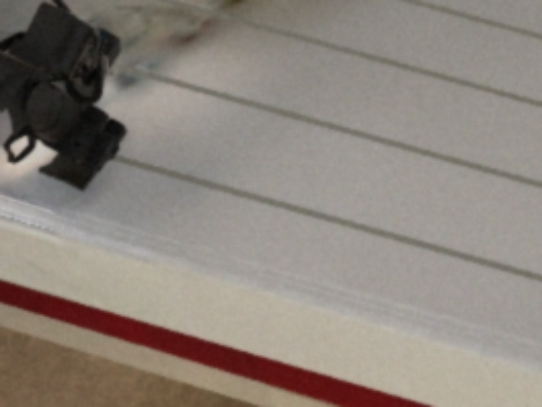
Say the depth of the point at [497, 77]. 5.0 feet
What is the Euclidean distance between the point at [89, 237] and the point at [442, 138]? 1.5 feet
Tell me the distance between the point at [130, 87] and the point at [497, 77]. 1.6 feet
Estimate how far the point at [257, 286] lies from the point at [510, 167] in the physical scene. 1.2 feet
Estimate depth: the point at [442, 138]. 4.9 feet
